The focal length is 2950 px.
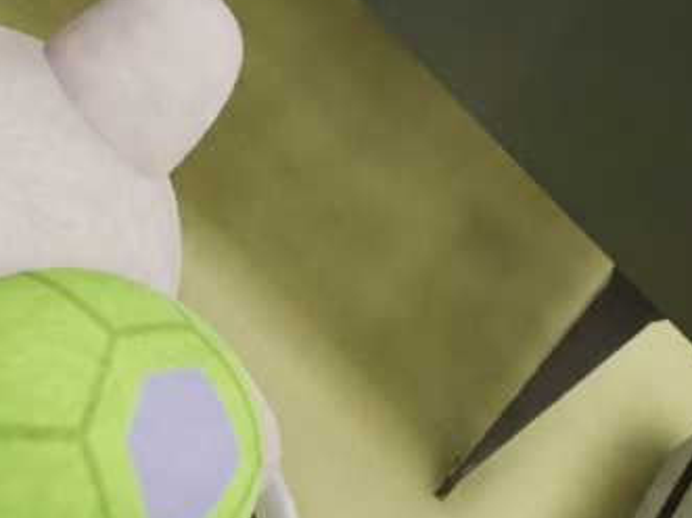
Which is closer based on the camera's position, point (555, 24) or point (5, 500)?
point (5, 500)

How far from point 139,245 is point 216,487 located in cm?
7.0

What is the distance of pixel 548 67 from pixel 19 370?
189 mm

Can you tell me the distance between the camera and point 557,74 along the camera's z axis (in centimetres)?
79.5

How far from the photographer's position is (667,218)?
2.638 feet

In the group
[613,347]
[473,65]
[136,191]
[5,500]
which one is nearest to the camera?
[5,500]

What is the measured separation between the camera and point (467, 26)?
79.9cm

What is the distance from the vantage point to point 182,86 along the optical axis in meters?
0.751

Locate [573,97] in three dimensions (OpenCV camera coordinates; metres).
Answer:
(0.062, -0.044, 0.797)

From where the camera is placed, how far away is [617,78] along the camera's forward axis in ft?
2.582

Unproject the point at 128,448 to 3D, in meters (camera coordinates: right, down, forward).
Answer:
(-0.051, 0.045, 0.695)

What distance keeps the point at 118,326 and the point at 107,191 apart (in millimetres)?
48

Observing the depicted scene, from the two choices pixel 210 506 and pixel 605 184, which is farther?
pixel 605 184

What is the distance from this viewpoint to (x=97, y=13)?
0.752 m

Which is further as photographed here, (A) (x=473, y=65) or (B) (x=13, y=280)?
(A) (x=473, y=65)

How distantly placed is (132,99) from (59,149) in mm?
27

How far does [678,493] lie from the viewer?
910 mm

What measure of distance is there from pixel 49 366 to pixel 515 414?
231mm

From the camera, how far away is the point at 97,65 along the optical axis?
74.4 cm

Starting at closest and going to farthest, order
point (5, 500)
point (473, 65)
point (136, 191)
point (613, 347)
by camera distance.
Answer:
point (5, 500)
point (136, 191)
point (473, 65)
point (613, 347)

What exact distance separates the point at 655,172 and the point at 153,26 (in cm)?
14.6

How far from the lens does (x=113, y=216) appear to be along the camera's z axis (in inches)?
29.18

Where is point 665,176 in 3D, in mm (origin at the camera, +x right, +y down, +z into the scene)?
(86, -22, 797)
